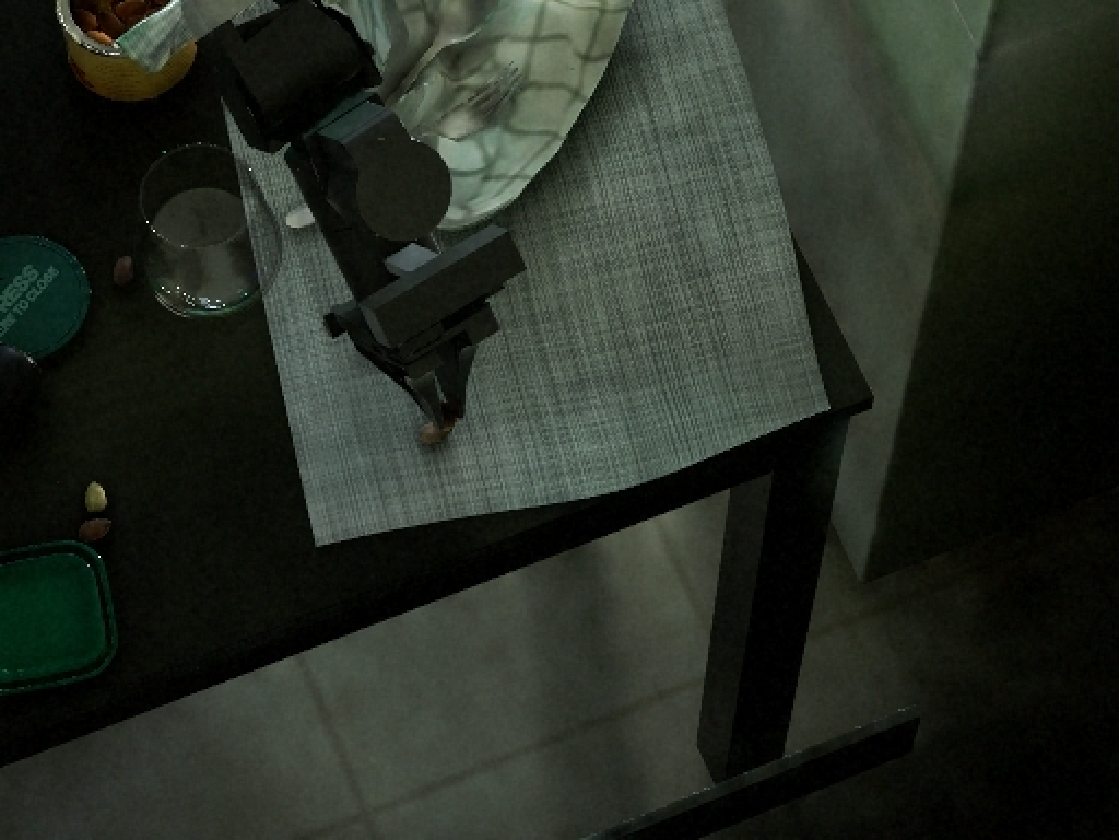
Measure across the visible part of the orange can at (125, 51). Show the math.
Real size ~ 8.2 cm
Edges: (68, 51), (196, 51)
Size in pixels = 196 - 68 = 128 px
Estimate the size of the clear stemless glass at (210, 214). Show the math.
Real size ~ 10.9 cm
Edges: (200, 321), (218, 145)
Size in pixels = sqrt((218 - 200)**2 + (321 - 145)**2) = 177 px
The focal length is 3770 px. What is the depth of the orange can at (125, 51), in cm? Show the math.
Distance = focal length * real size / size in pixels = 3770 * 8.2 / 128 = 241.5 cm
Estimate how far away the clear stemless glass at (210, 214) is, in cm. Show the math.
Distance = focal length * real size / size in pixels = 3770 * 10.9 / 177 = 232.2 cm
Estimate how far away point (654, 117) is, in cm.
238.7
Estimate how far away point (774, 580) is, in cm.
257.2
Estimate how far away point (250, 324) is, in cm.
232.7
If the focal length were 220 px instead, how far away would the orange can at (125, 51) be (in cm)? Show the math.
Distance = focal length * real size / size in pixels = 220 * 8.2 / 128 = 14.1 cm
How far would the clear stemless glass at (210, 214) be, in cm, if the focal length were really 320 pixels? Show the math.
Distance = focal length * real size / size in pixels = 320 * 10.9 / 177 = 19.7 cm
